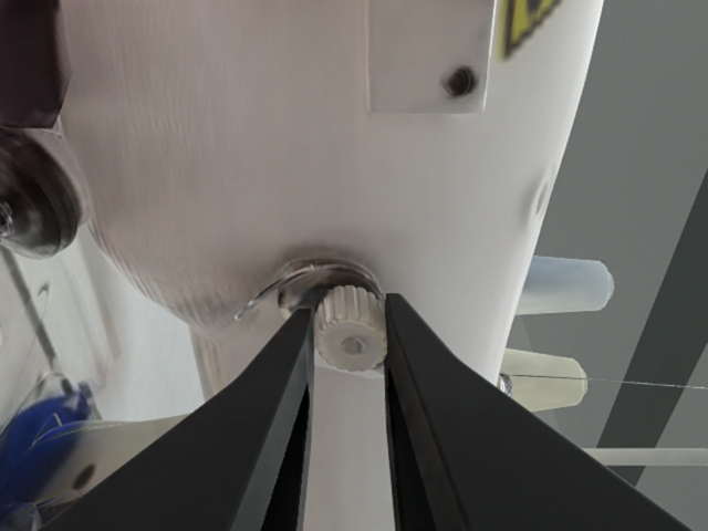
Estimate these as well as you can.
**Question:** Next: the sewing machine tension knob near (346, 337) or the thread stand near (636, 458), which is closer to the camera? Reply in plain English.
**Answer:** The sewing machine tension knob is closer to the camera.

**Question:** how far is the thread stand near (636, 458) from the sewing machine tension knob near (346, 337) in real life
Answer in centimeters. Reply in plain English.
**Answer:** About 67.6 cm, straight-line.

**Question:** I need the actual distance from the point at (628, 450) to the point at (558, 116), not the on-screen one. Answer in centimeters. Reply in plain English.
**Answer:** approx 65.8 cm

